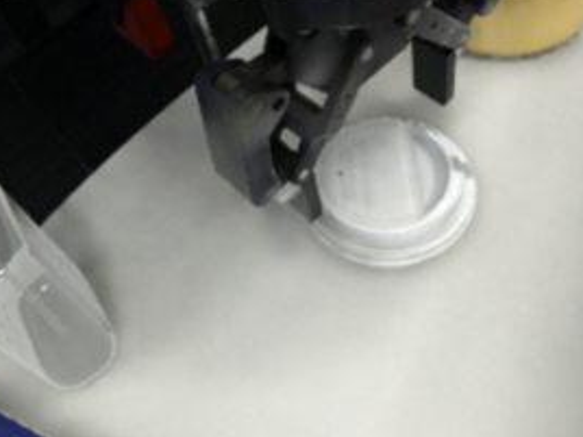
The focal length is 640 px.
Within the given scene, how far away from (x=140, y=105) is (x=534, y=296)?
1241mm

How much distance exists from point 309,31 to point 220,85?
3.6 cm

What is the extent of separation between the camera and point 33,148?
4.631 ft

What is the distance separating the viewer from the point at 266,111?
0.223 metres

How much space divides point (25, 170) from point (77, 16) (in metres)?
0.399

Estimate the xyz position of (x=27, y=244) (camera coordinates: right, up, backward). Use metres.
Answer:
(-0.106, -0.010, -0.252)

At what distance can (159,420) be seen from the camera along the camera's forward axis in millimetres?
306

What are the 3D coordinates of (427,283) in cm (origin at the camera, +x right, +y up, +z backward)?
(6.4, -3.0, -31.9)

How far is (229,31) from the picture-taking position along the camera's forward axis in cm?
60.2

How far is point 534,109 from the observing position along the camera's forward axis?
0.358 metres

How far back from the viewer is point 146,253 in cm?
35.3

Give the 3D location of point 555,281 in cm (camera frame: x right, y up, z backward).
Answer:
(12.1, -2.8, -30.9)

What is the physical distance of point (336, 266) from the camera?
0.331 m

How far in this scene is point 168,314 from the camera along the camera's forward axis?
1.090 ft

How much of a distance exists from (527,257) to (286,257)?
11.7 centimetres

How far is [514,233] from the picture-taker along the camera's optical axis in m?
0.324
